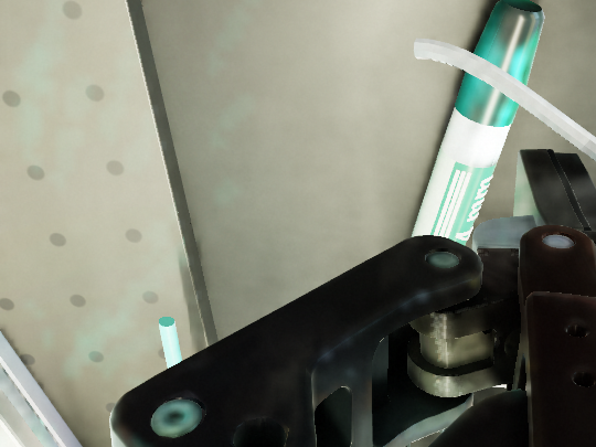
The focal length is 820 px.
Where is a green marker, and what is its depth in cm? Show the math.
Position in the image: (461, 144)
Endpoints: (432, 170), (487, 190)
Span in the image = sqrt((487 - 432)^2 + (190 - 170)^2) = 59 px
True span ≈ 1.8 cm
Depth = focal length * true span / span in the image = 820 * 1.8 / 59 = 25.0 cm
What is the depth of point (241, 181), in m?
0.268
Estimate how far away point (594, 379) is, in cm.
9.0
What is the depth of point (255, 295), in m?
0.292
